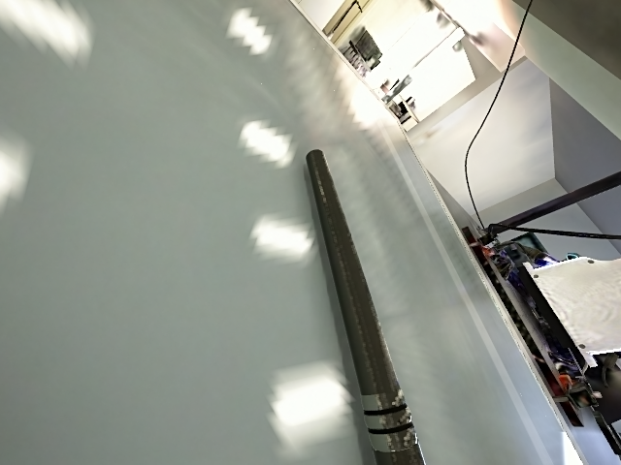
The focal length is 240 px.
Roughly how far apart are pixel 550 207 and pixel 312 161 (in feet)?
2.840

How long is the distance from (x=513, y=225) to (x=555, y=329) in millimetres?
374

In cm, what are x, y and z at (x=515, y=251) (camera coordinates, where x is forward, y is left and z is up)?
(77.8, -68.5, -5.8)

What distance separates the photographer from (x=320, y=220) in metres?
0.082

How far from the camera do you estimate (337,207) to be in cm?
8.1

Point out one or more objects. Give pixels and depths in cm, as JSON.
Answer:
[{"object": "dark pen", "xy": [366, 368], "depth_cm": 5.8}]

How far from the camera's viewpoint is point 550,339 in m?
0.482

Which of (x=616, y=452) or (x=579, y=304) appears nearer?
(x=579, y=304)

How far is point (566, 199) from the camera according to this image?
629 millimetres

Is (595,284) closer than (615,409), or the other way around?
(595,284)

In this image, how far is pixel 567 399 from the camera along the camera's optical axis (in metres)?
0.276

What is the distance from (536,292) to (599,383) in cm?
43.6

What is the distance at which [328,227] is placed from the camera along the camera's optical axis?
0.255ft

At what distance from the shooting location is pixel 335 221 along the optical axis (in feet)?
0.254

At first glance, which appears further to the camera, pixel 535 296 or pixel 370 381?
pixel 535 296

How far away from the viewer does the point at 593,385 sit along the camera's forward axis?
613 millimetres

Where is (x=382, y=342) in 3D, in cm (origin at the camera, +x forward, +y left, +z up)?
(6.1, -2.0, -2.8)

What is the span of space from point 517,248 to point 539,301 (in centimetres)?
16.2
